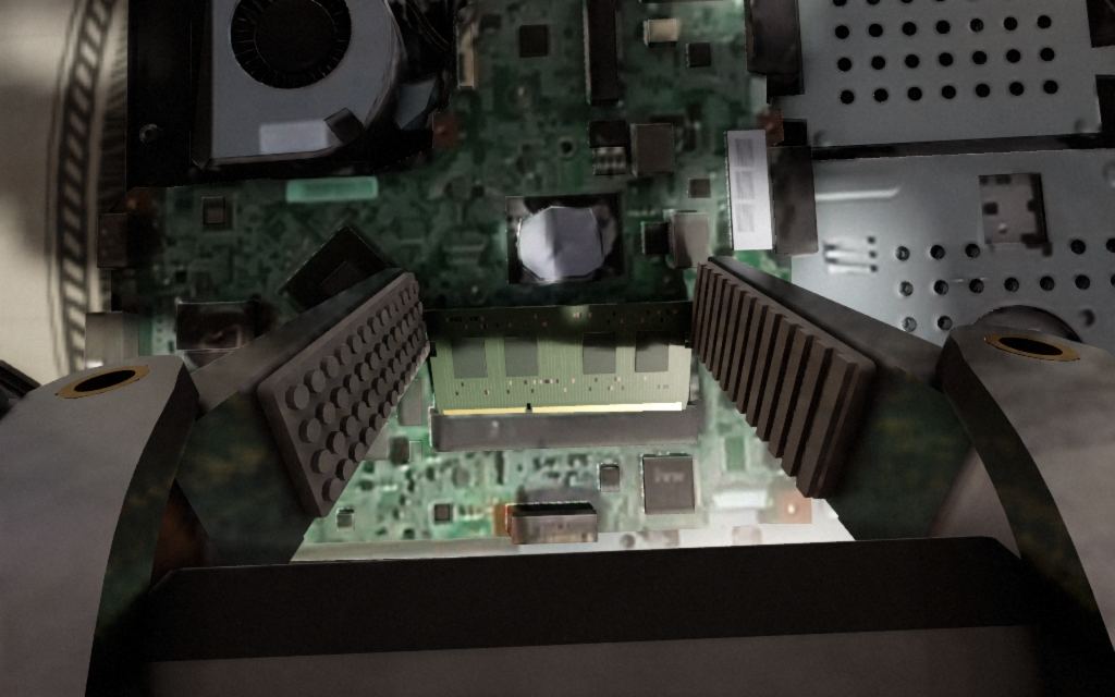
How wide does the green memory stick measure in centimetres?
roughly 2.9 centimetres
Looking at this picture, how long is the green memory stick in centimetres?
roughly 6.7 centimetres
